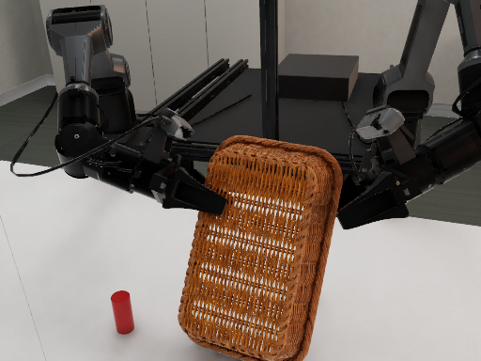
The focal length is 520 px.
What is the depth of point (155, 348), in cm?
73.4
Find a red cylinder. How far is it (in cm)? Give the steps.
Location: (118, 305)
Edges: (119, 290), (126, 334)
Apparent span = √((126 − 119)² + (334 − 290)²) = 45 px
Real span ≈ 6.6 cm
Distance from the camera = focal length × real span / apparent span = 520 × 6.6 / 45 = 76.3 cm
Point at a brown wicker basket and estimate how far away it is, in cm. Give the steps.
Location: (298, 330)
Edges: (193, 236), (326, 263)
Apparent span = √((326 − 193)² + (263 − 236)²) = 136 px
Real span ≈ 17.4 cm
Distance from the camera = focal length × real span / apparent span = 520 × 17.4 / 136 = 66.5 cm
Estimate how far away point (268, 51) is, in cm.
106.7
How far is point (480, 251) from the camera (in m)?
0.916
